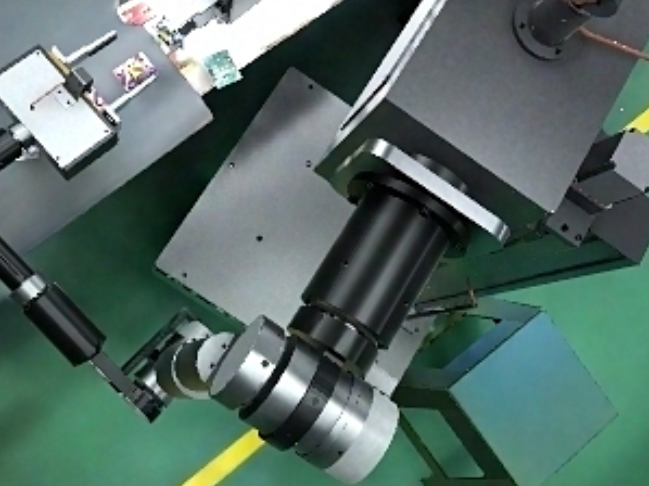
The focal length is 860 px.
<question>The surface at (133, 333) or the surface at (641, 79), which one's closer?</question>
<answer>surface at (133, 333)</answer>
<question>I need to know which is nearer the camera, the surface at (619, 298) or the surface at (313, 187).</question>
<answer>surface at (313, 187)</answer>
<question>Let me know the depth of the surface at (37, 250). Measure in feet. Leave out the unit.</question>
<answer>6.5</answer>
